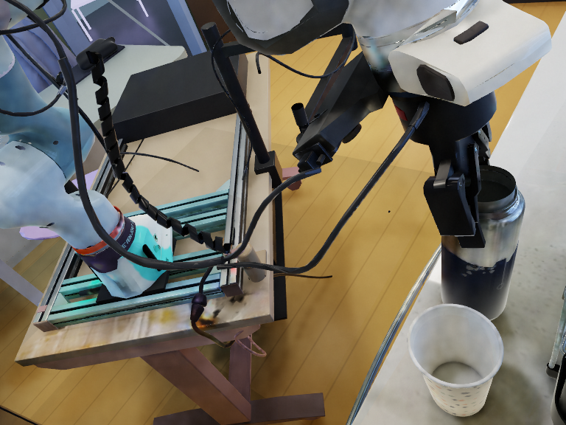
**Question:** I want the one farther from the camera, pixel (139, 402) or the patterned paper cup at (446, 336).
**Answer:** Farther: pixel (139, 402)

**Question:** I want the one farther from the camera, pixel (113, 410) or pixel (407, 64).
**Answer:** Farther: pixel (113, 410)

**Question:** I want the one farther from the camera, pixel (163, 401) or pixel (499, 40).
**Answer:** Farther: pixel (163, 401)

